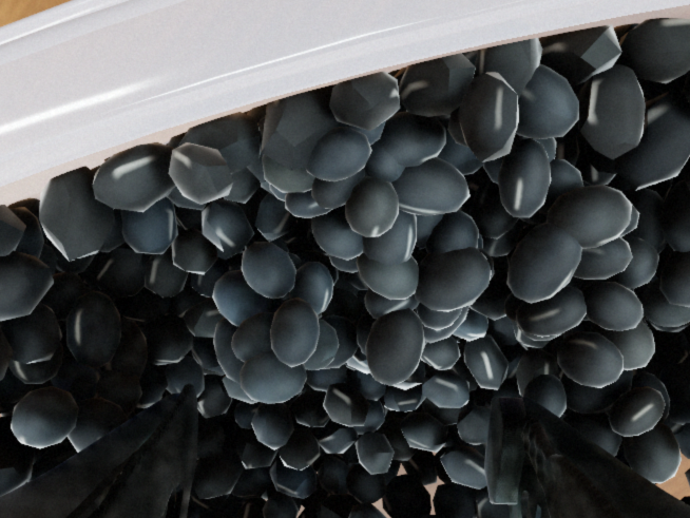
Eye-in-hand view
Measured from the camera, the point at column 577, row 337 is 3.5in away.
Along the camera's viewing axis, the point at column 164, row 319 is 4.3in out.
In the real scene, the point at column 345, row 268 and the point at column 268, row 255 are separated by 0.5in, point to point.
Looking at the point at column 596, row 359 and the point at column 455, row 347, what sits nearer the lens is the point at column 596, row 359.
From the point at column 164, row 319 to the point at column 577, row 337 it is 2.9in.
